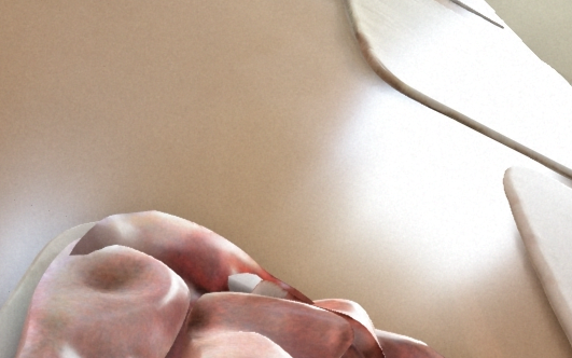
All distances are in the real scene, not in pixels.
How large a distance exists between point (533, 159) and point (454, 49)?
18.7 cm

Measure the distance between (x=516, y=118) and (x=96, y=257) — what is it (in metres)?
0.45

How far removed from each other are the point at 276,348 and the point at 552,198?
323 mm

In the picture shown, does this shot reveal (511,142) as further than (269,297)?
Yes

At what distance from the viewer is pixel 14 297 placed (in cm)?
12.9

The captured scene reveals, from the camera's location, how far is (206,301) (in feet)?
0.50

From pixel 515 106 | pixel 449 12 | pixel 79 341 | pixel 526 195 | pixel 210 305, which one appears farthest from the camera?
pixel 449 12

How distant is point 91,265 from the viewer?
143mm

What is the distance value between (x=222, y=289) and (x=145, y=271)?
27 mm

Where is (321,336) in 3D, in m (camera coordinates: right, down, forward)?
(0.008, 0.037, 0.148)

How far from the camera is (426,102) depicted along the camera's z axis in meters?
0.44

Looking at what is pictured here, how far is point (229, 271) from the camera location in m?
0.17

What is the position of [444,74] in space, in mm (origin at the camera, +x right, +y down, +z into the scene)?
(127, -83, 514)

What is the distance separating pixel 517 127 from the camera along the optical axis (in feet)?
1.64

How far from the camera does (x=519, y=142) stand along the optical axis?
46.7 centimetres

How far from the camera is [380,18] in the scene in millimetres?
560

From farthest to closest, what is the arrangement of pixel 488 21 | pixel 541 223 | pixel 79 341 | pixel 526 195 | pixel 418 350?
pixel 488 21 > pixel 526 195 > pixel 541 223 > pixel 418 350 > pixel 79 341

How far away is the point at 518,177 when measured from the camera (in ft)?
1.31

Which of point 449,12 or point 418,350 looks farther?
point 449,12

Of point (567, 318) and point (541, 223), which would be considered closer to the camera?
point (567, 318)

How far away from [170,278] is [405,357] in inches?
2.72

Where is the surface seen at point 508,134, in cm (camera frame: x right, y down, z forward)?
(16.2, -3.3, 47.0)

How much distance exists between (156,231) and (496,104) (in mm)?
422
